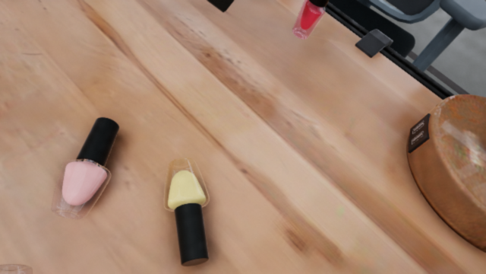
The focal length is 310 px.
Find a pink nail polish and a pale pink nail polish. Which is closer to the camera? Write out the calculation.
Pink nail polish: at (303, 23), depth ≈ 25.4 cm
Pale pink nail polish: at (83, 188), depth ≈ 16.8 cm
Compare the depths: 16.8 < 25.4
Closer to the camera: pale pink nail polish
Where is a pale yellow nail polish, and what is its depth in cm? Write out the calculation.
Location: (184, 191)
Opposite edges: (164, 186), (203, 180)
Size in the image = √((203 - 164)² + (186 - 180)²) = 39 px
Physical size ≈ 2.3 cm
Depth = focal length · physical size / size in the image = 310 · 2.3 / 39 = 18.3 cm
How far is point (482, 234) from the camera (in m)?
0.216
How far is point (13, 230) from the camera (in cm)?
16.4
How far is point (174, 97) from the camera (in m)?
0.240
